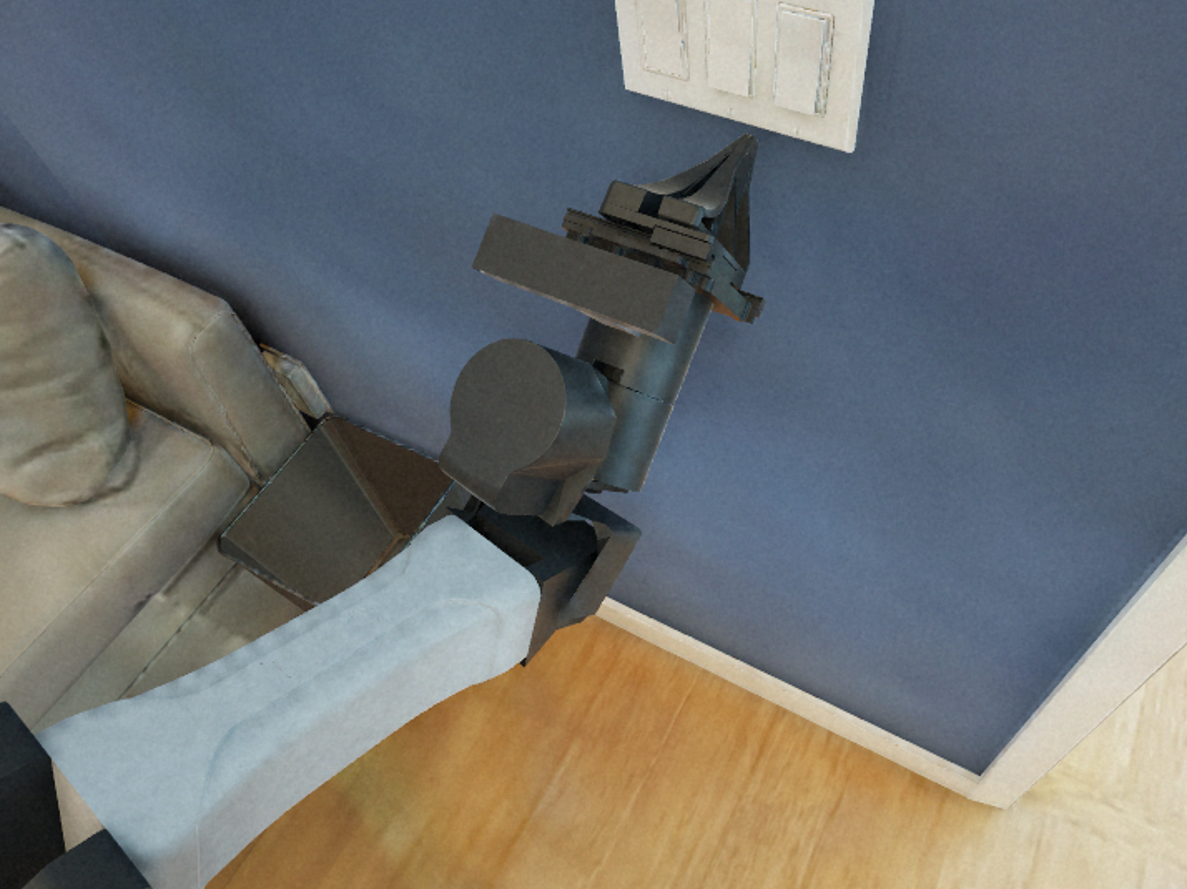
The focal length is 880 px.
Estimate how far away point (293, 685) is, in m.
0.324
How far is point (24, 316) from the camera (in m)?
1.095
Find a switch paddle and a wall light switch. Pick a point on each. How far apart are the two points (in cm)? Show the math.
Switch paddle: at (803, 39), depth ≈ 49.3 cm
Wall light switch: at (847, 7), depth ≈ 46.8 cm
Offset in the image plane ≈ 2.1 cm
Depth offset = 49.3 − 46.8 = 2.5 cm
Distance = √(offset in the image plane² + depth offset²) = √(2.1² + 2.5²) = 3.3 cm
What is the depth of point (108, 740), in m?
0.291
